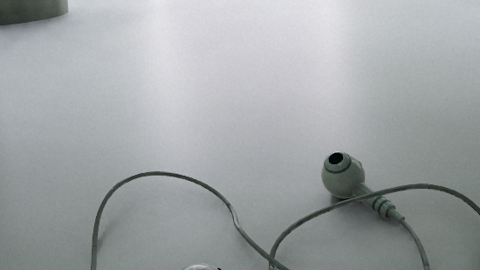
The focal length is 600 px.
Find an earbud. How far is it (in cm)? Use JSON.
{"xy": [337, 172], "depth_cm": 19.1}
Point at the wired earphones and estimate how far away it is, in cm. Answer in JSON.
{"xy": [401, 223], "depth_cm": 17.9}
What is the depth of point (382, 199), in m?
0.185
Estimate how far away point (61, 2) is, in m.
0.663
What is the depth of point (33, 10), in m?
0.634
